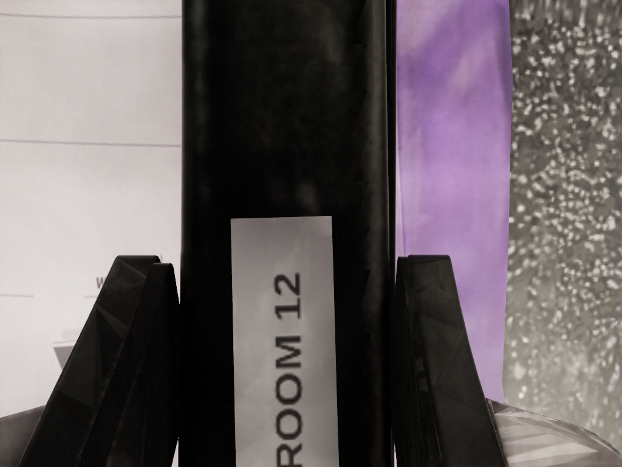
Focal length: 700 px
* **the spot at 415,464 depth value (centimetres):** 7.3
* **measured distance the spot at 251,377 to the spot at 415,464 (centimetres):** 2.2
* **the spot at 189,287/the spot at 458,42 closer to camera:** spot at 189,287
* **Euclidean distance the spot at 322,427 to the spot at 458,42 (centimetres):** 12.2
